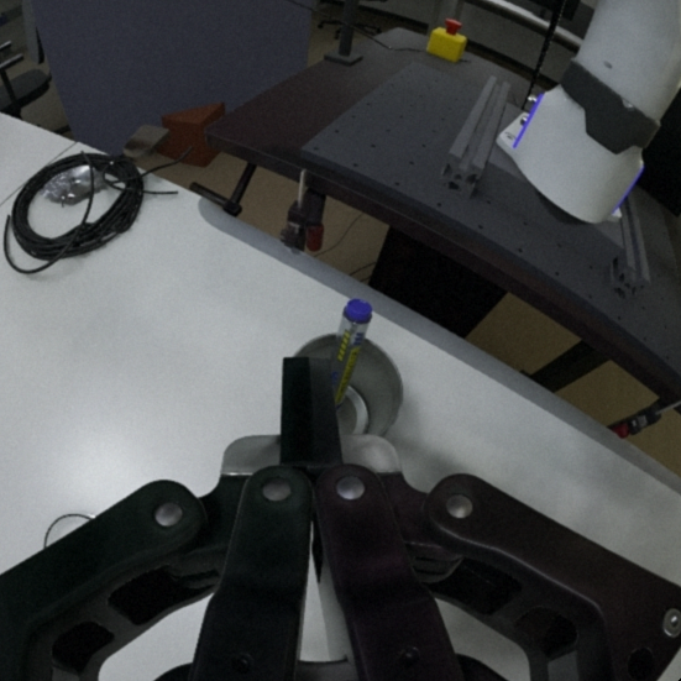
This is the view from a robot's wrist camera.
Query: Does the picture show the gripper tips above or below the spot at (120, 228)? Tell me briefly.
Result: The gripper tips appear below the spot at (120, 228) in the picture.
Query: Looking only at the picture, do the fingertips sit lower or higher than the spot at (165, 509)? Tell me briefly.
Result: In the picture, the fingertips appear higher than the spot at (165, 509).
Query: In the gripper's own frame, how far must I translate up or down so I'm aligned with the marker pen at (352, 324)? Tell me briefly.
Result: It's 48mm down in the gripper's frame.
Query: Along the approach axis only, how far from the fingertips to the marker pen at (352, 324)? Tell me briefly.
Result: Around 119mm forward.
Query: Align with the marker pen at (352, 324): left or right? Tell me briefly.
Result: Right, as far as I can tell.
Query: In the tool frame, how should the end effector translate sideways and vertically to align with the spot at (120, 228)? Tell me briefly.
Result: Go 226mm left and 31mm down.
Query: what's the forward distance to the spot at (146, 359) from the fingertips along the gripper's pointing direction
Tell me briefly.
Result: Around 199mm to go.
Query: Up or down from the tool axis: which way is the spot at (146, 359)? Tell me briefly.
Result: It's down in the gripper's frame.
